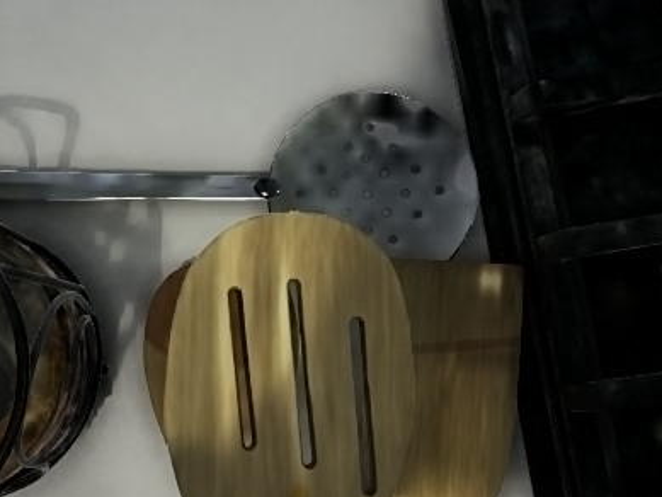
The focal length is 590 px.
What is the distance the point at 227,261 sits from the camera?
0.487ft

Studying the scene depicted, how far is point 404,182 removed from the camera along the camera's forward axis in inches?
10.10

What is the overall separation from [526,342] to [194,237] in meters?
0.143

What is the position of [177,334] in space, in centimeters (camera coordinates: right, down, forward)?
(-3.8, 2.1, 13.9)

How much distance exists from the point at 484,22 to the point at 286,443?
0.199m

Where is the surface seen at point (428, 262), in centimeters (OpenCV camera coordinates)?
(3.7, 0.7, 24.0)

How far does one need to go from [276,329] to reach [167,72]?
0.524 ft

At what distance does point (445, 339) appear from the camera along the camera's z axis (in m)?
0.235

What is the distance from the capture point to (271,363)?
0.488 ft

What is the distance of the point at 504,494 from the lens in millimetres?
234

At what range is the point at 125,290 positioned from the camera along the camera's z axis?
24.3 centimetres

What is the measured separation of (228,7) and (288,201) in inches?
3.66

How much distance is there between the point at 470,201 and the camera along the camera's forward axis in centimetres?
25.1

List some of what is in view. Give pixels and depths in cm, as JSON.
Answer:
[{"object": "steel skimmer", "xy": [298, 172], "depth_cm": 25.3}, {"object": "round black wire container", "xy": [24, 370], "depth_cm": 15.6}]

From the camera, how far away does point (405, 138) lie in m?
0.259
